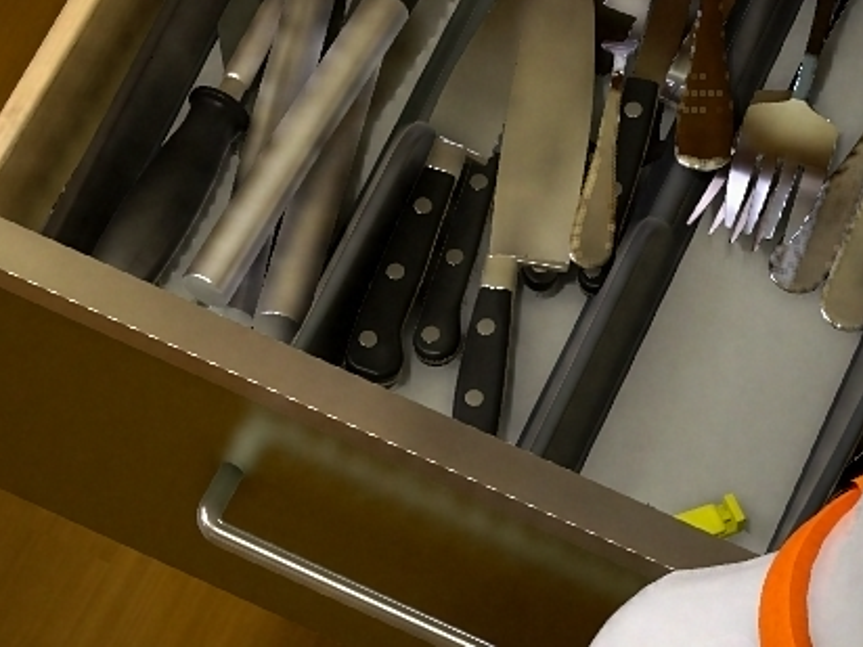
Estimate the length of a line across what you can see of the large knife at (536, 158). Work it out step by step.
Actual size ≈ 3.6 cm
Endpoints: (501, 152), (584, 168)
Apparent size = sqrt((584 - 501)^2 + (168 - 152)^2) = 85 px
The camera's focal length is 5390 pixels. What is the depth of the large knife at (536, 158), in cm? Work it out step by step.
Depth = focal length * actual size / apparent size = 5390 * 3.6 / 85 = 228.3 cm
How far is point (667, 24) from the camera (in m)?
2.287
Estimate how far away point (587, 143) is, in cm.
225.0
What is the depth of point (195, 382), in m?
2.066
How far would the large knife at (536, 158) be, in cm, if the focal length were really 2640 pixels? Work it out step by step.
Depth = focal length * actual size / apparent size = 2640 * 3.6 / 85 = 111.8 cm
